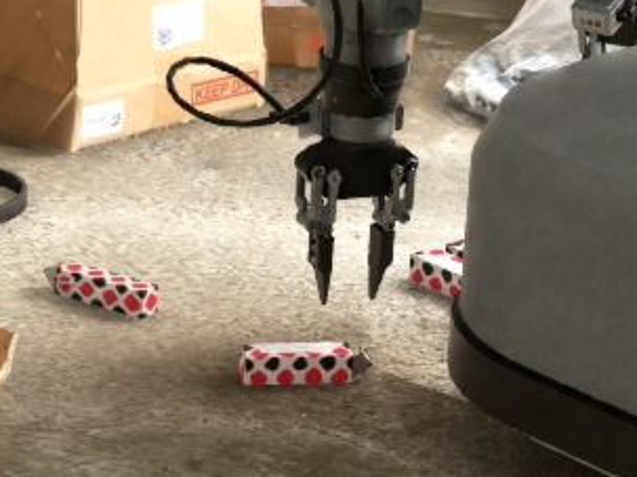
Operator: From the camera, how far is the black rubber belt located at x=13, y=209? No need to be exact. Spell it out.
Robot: Two hundred twenty-one centimetres
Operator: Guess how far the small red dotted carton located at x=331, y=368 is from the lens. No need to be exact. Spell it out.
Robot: One hundred ninety centimetres
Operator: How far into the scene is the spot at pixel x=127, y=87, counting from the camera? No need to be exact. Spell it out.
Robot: Two hundred forty-one centimetres
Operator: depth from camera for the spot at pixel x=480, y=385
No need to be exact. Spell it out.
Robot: One hundred seventy-one centimetres
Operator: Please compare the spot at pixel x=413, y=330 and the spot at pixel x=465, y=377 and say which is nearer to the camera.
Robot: The spot at pixel x=465, y=377
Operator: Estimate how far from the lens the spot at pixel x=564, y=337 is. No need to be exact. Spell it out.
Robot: One hundred sixty-four centimetres
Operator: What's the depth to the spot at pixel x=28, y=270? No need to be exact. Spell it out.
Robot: Two hundred ten centimetres
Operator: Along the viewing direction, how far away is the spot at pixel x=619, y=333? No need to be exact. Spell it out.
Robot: One hundred sixty-one centimetres
